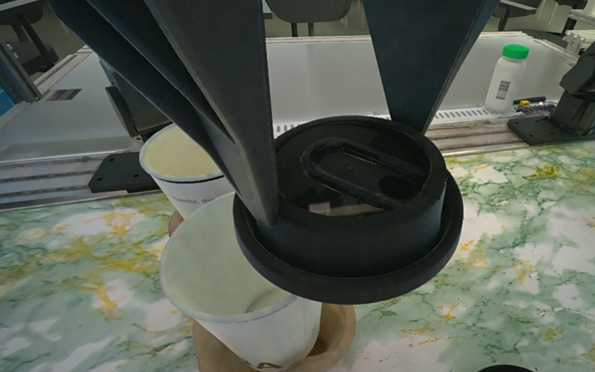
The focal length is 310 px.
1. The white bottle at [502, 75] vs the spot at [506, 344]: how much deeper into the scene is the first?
233 millimeters
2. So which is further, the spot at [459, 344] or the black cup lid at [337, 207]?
the spot at [459, 344]
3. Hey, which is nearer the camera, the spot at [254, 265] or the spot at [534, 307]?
the spot at [254, 265]
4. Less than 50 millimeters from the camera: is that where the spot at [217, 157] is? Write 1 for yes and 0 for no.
0
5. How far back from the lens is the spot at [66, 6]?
84 millimeters
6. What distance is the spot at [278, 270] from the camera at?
98 millimeters
